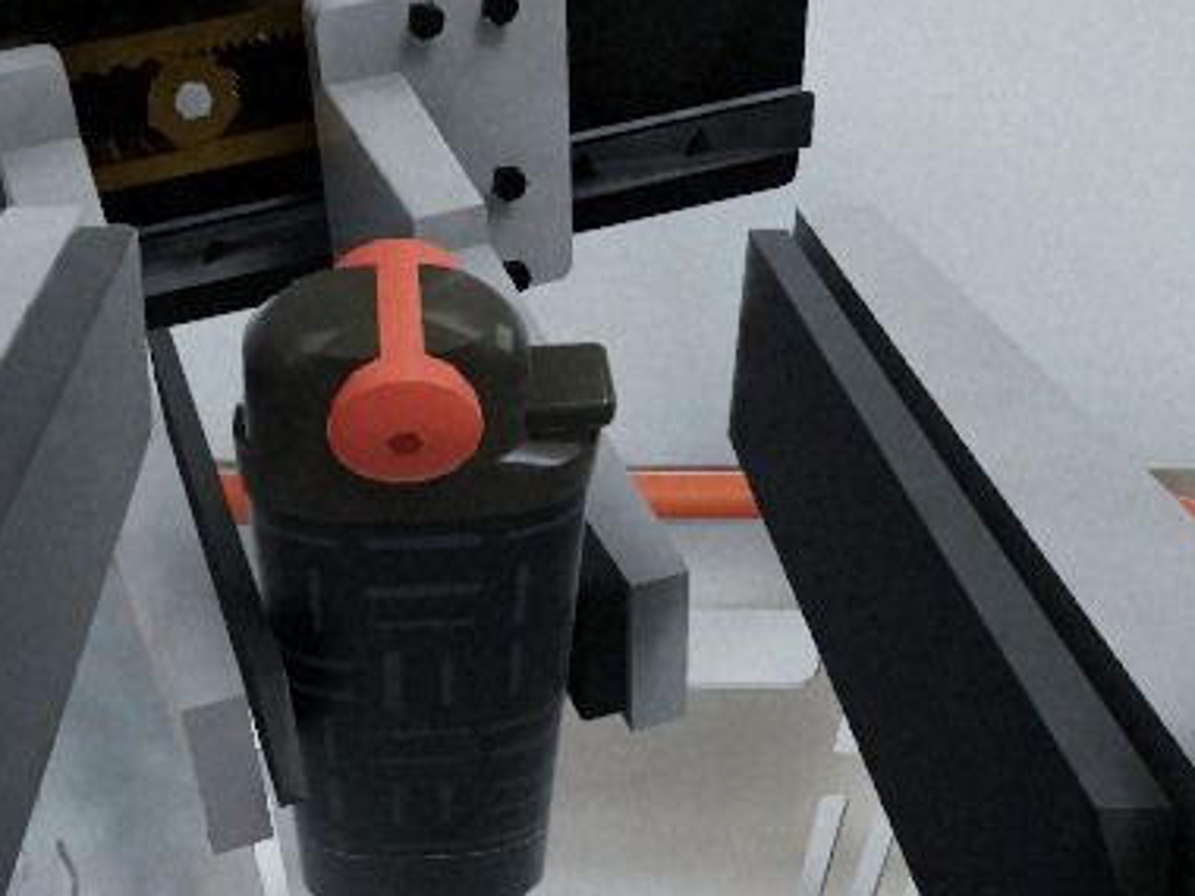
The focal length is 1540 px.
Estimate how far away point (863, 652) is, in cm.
6.0
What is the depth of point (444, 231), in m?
0.14
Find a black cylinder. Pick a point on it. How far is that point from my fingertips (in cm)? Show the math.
Where the fingertips would meet: at (437, 328), depth ≈ 8.3 cm
Black cylinder: at (426, 759), depth ≈ 10.7 cm
Ahead = object depth − fingertip depth = 10.7 − 8.3 = 2.4 cm
Right of the fingertips ≈ 0.0 cm
Down from the fingertips ≈ 2.9 cm
Total distance = √(ahead² + right² + down²) = √(2.4² + 0.0² + 2.9²) = 3.8 cm
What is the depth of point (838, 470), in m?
0.06
